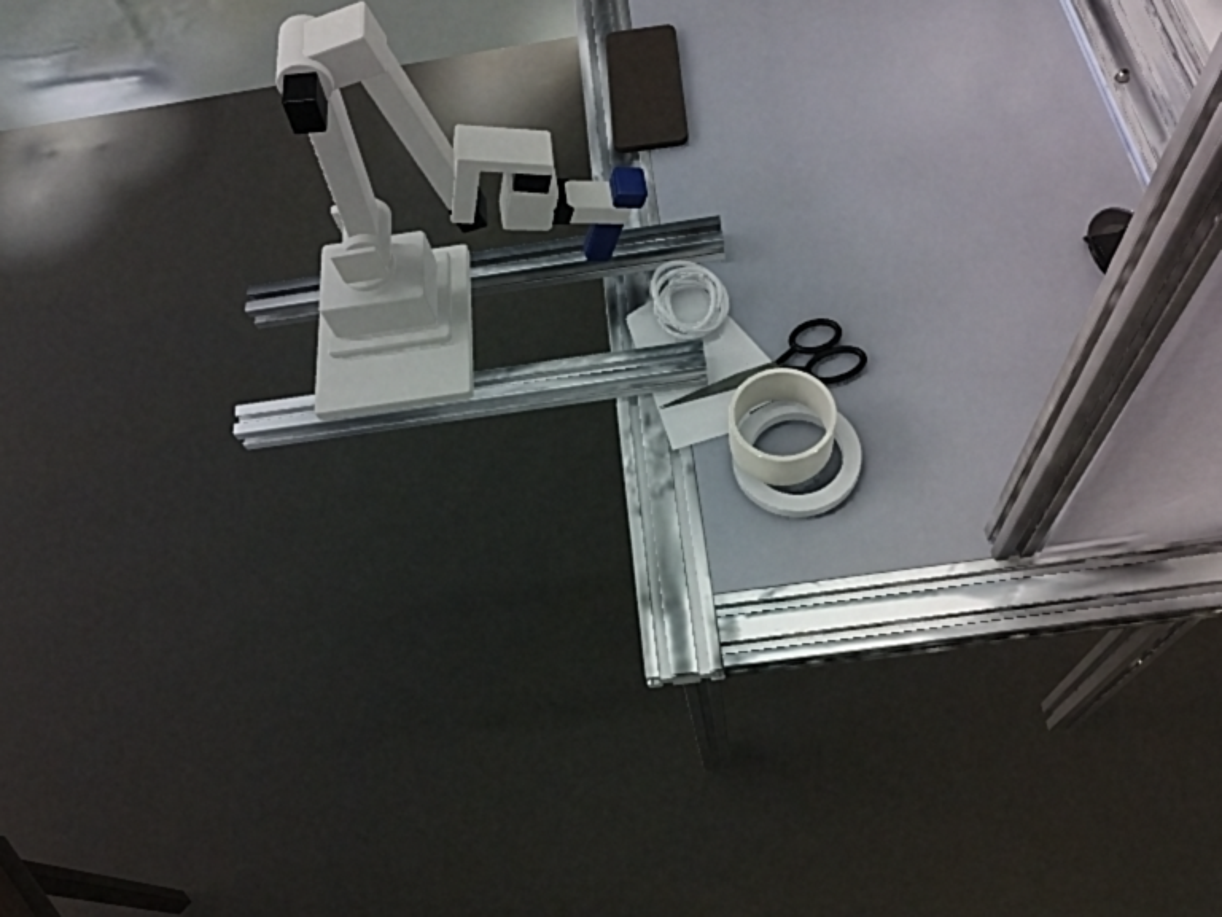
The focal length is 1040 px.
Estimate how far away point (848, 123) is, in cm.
101.9
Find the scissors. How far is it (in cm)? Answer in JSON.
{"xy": [724, 386], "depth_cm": 89.2}
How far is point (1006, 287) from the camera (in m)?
0.910
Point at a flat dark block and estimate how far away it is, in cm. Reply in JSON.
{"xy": [645, 96], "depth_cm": 105.6}
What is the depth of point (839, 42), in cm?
107.2
